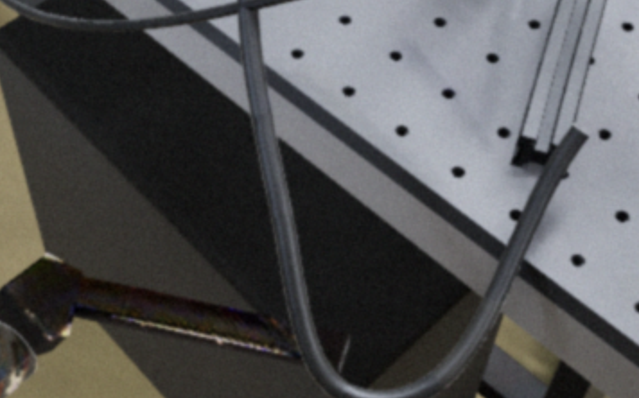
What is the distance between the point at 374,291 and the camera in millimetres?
866

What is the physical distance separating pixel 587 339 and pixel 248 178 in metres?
0.51

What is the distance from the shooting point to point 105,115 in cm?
95.6

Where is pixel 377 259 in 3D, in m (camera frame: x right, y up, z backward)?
(0.044, -0.046, -0.883)

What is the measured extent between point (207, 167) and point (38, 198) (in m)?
0.31

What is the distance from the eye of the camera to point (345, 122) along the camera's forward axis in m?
0.48

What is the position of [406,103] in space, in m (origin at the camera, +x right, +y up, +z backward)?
(0.036, 0.040, -0.488)

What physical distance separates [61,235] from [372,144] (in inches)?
30.12

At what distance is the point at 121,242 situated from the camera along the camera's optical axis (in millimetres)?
1032

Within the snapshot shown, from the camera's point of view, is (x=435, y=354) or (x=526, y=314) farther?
(x=435, y=354)

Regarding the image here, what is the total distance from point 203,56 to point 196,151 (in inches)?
15.97

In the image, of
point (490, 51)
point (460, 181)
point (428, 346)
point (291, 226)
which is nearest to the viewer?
point (291, 226)

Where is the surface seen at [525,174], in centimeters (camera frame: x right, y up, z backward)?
(8.3, 1.0, -46.8)

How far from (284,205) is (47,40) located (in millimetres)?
636

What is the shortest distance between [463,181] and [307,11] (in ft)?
0.37

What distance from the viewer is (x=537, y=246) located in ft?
1.46

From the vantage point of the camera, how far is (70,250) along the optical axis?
1.18 metres

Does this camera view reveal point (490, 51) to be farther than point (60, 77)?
No

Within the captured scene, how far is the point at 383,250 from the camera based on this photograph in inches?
34.97

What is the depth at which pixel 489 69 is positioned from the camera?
50.2 cm

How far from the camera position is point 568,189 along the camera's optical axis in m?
0.46

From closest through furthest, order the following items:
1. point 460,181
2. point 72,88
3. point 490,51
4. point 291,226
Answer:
point 291,226 → point 460,181 → point 490,51 → point 72,88

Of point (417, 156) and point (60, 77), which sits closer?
point (417, 156)
